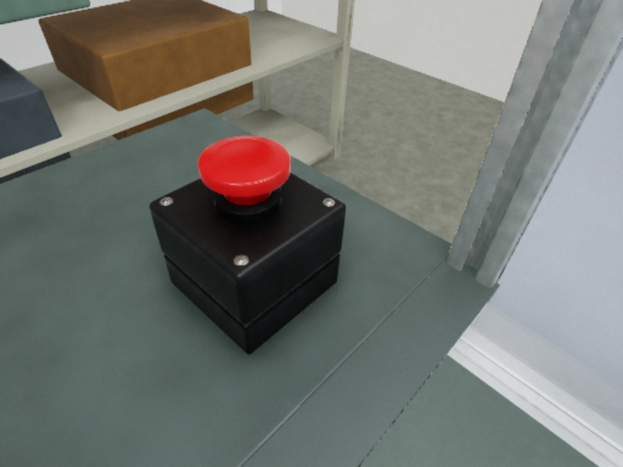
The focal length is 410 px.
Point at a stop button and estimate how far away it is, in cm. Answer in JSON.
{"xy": [247, 251], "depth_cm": 17.1}
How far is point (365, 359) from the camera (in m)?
0.20
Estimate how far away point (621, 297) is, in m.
0.19
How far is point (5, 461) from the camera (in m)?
0.16
